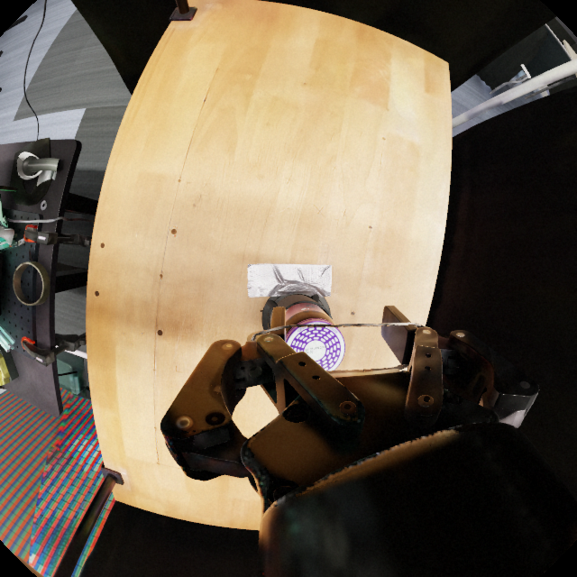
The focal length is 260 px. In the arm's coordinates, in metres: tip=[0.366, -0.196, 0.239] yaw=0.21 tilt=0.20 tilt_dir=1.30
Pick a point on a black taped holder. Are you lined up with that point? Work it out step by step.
Black taped holder: pixel (279, 283)
Spot straight below the gripper: (292, 280)
Offset right in the picture ~ -0.019 m
Offset up in the picture ~ -0.004 m
Picture right, in the arm's axes = (cos(yaw), sin(yaw)) = (cos(0.21), sin(0.21)) = (0.978, 0.208)
Picture up, in the arm's axes = (-sin(yaw), cos(yaw)) = (-0.208, 0.978)
Move = offset right * picture right + offset up * picture up = -0.019 * (0.978, 0.208) + (-0.004) * (-0.208, 0.978) = (-0.018, -0.008) m
New position = tip + move = (0.366, -0.196) + (-0.018, -0.008) = (0.348, -0.204) m
Length of the move = sqrt((-0.018)**2 + (-0.008)**2) = 0.01970 m
Lined up (within 0.02 m)? 0.01970 < 0.02, so yes
